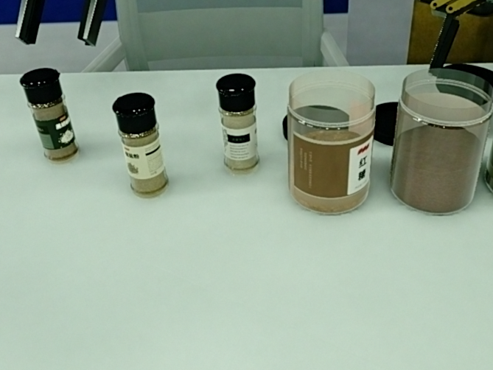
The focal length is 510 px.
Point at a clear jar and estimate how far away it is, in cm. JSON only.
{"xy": [345, 128], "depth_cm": 44.1}
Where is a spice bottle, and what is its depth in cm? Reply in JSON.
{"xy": [63, 134], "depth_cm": 57.0}
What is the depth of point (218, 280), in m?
0.43
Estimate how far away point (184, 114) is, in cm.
67.4
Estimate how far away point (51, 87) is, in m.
0.54
